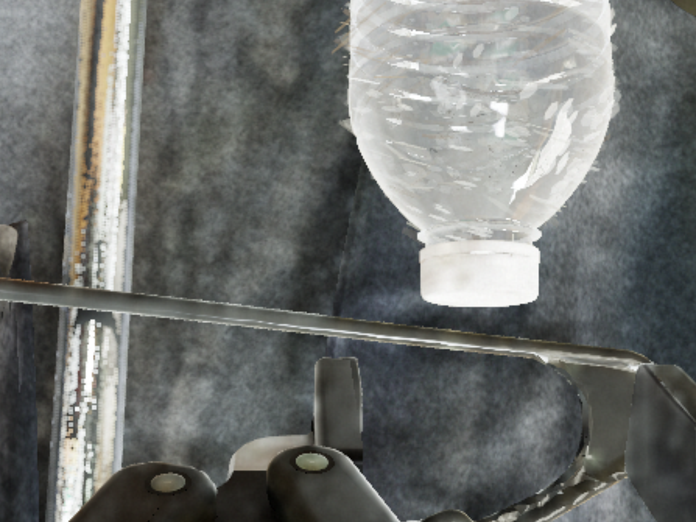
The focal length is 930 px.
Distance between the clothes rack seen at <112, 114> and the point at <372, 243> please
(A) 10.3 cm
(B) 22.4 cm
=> A
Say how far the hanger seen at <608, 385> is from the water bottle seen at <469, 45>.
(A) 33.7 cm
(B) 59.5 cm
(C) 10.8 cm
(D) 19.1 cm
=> D
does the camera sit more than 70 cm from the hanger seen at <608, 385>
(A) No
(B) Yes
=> A
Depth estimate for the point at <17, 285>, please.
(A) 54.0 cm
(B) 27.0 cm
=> B
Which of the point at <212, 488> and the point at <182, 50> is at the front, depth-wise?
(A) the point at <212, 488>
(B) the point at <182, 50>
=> A
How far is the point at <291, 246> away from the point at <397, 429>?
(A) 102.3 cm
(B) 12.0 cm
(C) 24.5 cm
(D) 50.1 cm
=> B
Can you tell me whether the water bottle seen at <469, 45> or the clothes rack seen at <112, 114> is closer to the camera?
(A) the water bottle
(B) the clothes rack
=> A
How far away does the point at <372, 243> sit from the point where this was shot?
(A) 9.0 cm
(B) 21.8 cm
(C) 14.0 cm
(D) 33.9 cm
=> D
